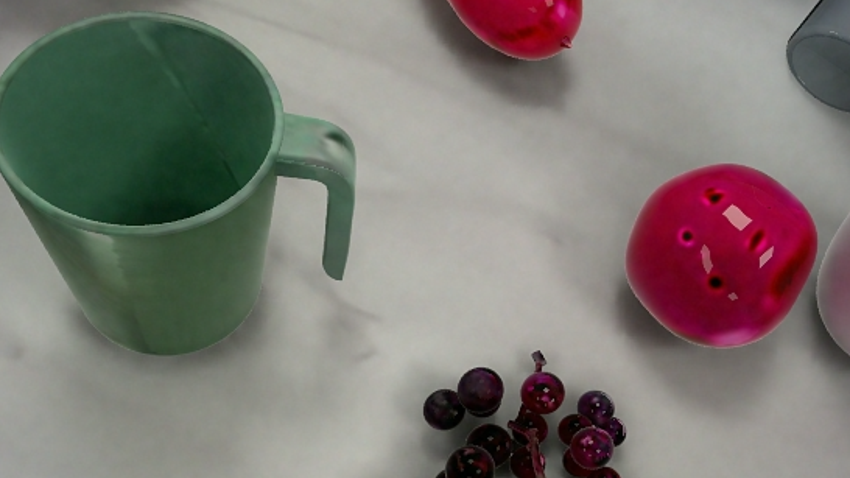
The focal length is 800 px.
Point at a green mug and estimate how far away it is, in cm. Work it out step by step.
Location: (120, 111)
Edges: (92, 15), (258, 295)
Apparent span = √((258 − 92)² + (295 − 15)²) = 326 px
True span ≈ 11.5 cm
Distance from the camera = focal length × true span ÷ apparent span = 800 × 11.5 ÷ 326 = 28.2 cm
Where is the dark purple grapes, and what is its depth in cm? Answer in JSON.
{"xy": [586, 450], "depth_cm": 31.0}
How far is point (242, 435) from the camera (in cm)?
31.8
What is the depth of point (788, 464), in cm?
35.4
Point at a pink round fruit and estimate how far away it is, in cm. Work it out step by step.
Location: (749, 243)
Edges: (671, 333), (766, 174)
Apparent span = √((766 − 671)² + (333 − 174)²) = 185 px
True span ≈ 7.7 cm
Distance from the camera = focal length × true span ÷ apparent span = 800 × 7.7 ÷ 185 = 33.3 cm
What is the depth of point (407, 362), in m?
0.345
